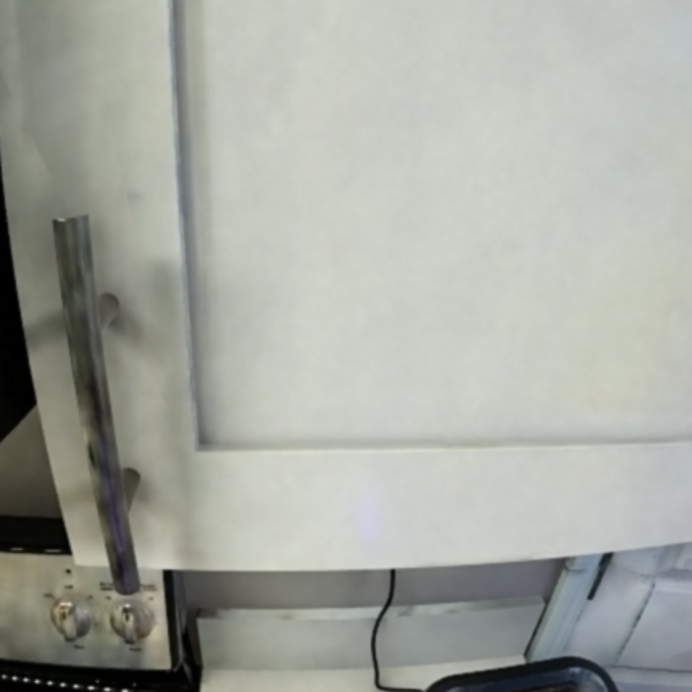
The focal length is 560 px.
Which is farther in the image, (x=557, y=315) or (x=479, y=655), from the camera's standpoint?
(x=479, y=655)

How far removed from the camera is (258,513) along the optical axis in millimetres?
233

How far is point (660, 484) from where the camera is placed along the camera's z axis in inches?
10.15

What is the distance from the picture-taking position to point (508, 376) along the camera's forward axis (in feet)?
0.760

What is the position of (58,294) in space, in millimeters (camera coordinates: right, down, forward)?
(-106, -22, 190)

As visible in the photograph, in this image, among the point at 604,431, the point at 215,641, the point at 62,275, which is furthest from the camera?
the point at 215,641

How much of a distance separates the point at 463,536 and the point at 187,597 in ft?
1.792

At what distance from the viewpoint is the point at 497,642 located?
716mm

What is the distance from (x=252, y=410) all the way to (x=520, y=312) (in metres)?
0.116

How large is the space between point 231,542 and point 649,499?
0.215 m

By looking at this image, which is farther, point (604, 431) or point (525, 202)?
point (604, 431)

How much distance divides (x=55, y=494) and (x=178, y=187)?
0.548 m

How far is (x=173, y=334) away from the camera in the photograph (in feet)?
0.662

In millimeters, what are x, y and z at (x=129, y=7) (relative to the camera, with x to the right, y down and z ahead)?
(-67, -120, 160)

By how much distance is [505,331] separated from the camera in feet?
0.736

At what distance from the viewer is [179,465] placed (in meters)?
0.221

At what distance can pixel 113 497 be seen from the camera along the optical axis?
7.25 inches

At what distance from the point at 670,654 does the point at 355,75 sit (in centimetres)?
99.2

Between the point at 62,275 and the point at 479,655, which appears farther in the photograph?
the point at 479,655

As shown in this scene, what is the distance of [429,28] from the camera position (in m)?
0.181

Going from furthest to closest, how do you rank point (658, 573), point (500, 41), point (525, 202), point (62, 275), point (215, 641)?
point (658, 573), point (215, 641), point (525, 202), point (500, 41), point (62, 275)

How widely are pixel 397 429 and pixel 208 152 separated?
13.3 centimetres

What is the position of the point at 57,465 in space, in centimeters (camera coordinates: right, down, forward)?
(-12.3, 5.0, 21.4)
